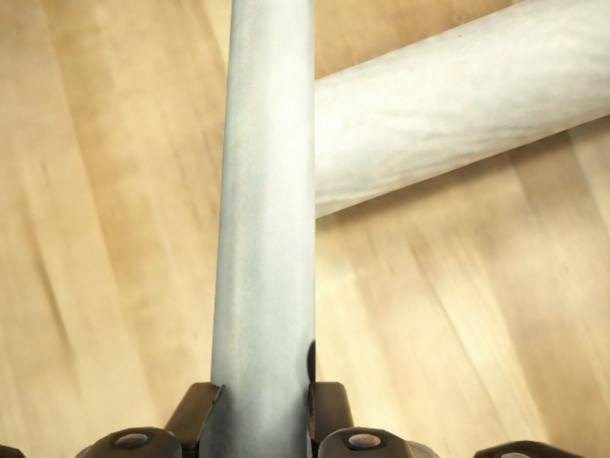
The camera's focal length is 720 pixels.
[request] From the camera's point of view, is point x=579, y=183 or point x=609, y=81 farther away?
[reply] point x=579, y=183
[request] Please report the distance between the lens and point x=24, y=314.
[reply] ~13.2 in
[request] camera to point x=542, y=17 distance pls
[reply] ~10.5 in
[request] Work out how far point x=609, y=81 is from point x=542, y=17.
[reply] ~1.3 in
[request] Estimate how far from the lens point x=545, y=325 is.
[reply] ~11.7 in
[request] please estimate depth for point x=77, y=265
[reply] ~13.2 in
